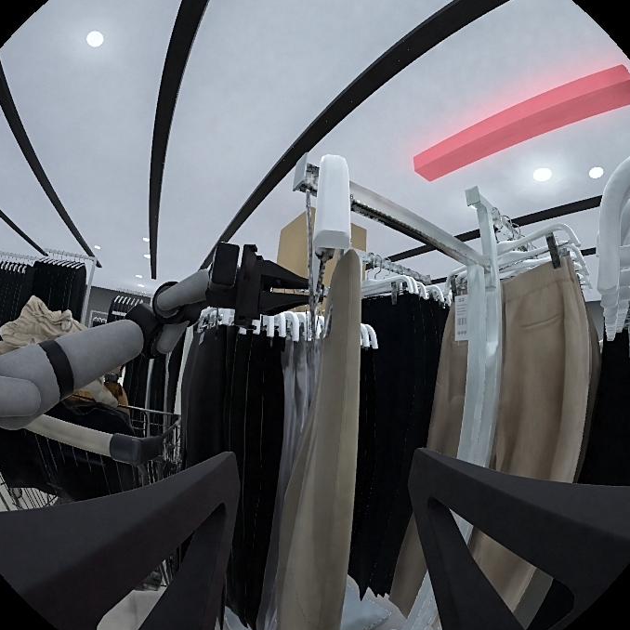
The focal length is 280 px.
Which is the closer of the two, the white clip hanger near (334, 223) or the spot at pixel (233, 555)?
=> The white clip hanger near (334, 223)
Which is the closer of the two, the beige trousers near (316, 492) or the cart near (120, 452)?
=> The beige trousers
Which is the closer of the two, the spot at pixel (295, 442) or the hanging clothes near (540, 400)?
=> The hanging clothes near (540, 400)
